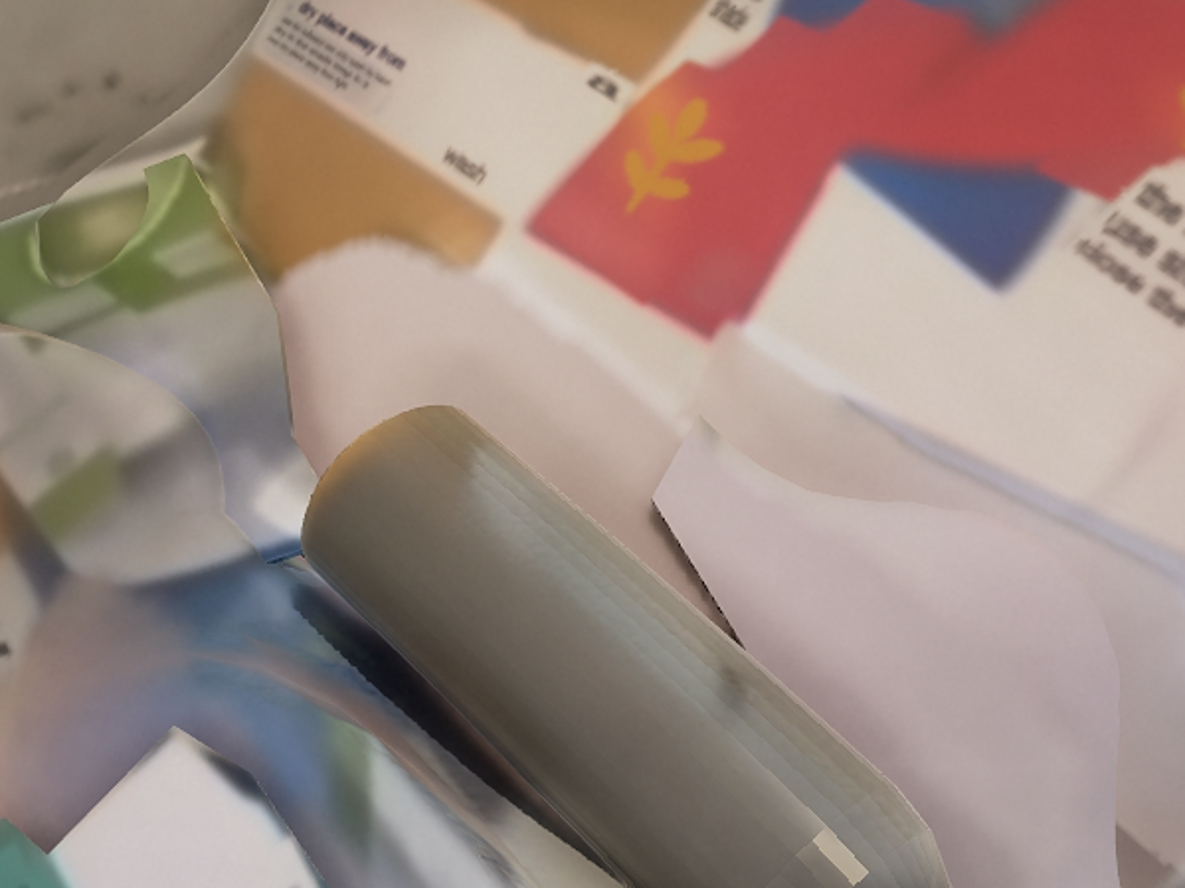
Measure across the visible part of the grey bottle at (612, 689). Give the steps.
Physical span ~ 5.8 cm
Endpoints: (528, 783), (691, 603)
Apparent span = sqrt((691 - 528)**2 + (783 - 603)**2) = 243 px
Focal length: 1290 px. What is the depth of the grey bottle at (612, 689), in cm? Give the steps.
Distance = focal length * physical span / apparent span = 1290 * 5.8 / 243 = 30.8 cm
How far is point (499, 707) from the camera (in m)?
0.30
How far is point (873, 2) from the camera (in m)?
0.37
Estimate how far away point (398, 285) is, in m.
0.43
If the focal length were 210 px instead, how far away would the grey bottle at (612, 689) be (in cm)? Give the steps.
Distance = focal length * physical span / apparent span = 210 * 5.8 / 243 = 5.0 cm
